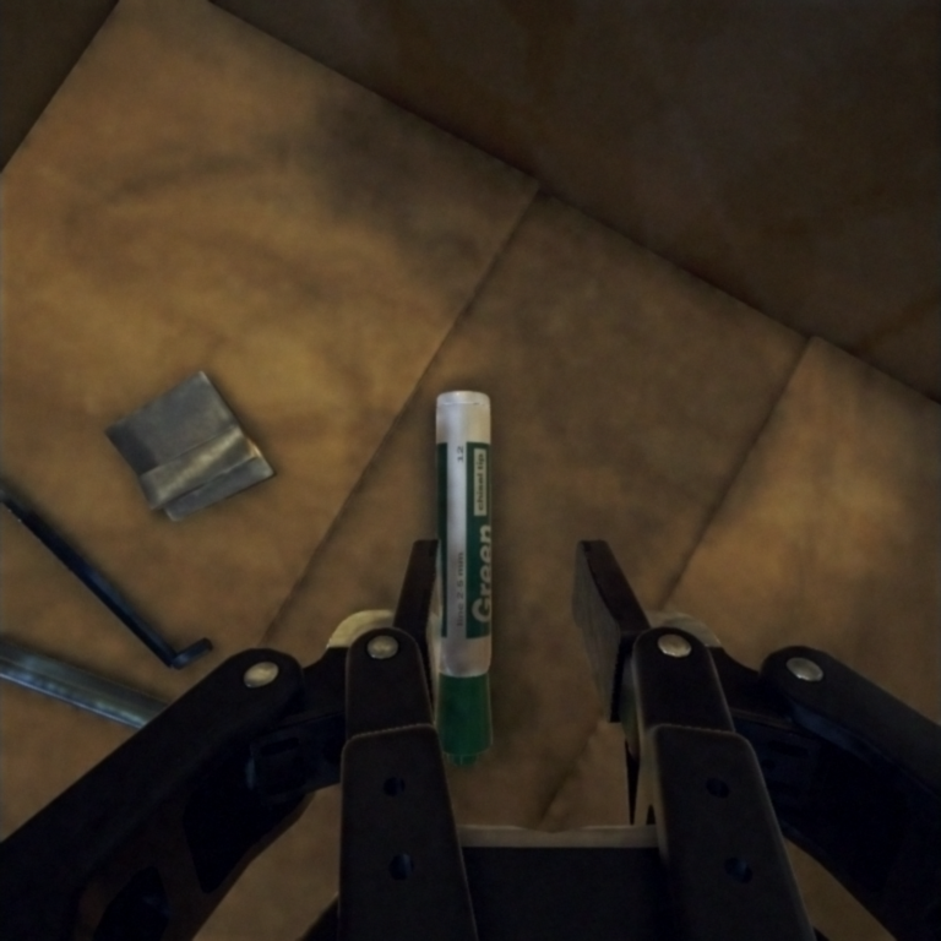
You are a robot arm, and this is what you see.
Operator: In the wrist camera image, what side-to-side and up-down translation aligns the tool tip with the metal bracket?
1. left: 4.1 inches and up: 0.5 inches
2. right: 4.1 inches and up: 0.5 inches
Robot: 1. left: 4.1 inches and up: 0.5 inches
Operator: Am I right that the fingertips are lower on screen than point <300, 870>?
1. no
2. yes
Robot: 1. no
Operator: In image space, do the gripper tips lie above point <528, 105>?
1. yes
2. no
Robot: 2. no
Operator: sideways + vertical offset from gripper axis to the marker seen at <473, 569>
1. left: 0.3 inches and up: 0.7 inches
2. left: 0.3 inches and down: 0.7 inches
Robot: 2. left: 0.3 inches and down: 0.7 inches
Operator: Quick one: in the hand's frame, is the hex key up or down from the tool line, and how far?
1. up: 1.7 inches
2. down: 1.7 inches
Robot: 2. down: 1.7 inches
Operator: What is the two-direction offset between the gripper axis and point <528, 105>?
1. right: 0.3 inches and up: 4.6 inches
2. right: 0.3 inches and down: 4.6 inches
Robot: 1. right: 0.3 inches and up: 4.6 inches
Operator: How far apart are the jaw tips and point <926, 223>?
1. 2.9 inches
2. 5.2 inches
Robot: 2. 5.2 inches
